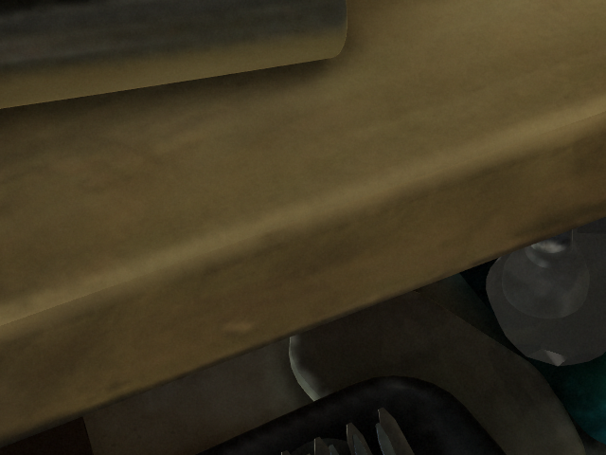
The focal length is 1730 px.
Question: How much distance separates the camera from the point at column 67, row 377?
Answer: 26.1 cm

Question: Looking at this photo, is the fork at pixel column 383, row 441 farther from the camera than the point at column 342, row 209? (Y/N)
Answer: Y

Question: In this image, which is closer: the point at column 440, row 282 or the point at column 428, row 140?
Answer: the point at column 428, row 140

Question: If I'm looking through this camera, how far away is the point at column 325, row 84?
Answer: 28.9 cm

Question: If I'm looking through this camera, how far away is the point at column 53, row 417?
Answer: 26.5 cm

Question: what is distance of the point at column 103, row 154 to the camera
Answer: 27.4 cm

